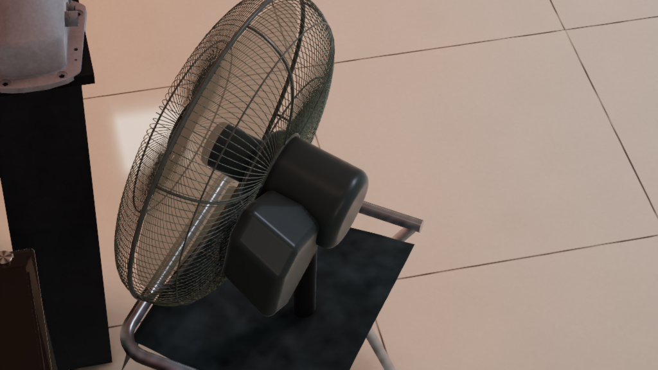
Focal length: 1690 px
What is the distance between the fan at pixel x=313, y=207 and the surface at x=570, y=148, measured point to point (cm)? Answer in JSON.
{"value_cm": 121}

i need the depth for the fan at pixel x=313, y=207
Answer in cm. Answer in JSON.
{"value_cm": 233}

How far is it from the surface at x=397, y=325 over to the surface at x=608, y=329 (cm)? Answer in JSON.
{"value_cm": 39}

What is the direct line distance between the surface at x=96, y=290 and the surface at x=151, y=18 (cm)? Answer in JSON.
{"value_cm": 96}

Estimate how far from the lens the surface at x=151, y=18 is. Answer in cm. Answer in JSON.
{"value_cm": 366}

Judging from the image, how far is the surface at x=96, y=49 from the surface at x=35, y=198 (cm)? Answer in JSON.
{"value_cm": 96}

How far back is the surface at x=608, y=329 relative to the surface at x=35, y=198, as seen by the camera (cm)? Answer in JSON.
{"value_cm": 43}

